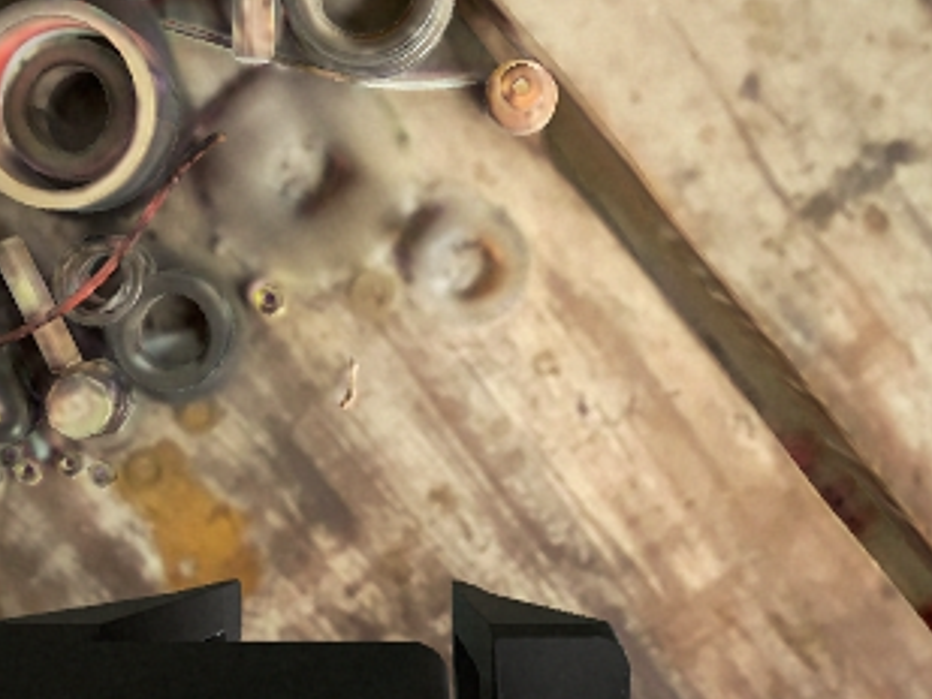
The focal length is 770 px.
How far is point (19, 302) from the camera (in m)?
0.20
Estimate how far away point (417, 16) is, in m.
0.18
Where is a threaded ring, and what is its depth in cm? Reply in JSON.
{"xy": [378, 49], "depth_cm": 18.5}
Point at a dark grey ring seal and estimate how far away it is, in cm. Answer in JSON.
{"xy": [131, 351], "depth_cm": 19.8}
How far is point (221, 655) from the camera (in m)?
0.11
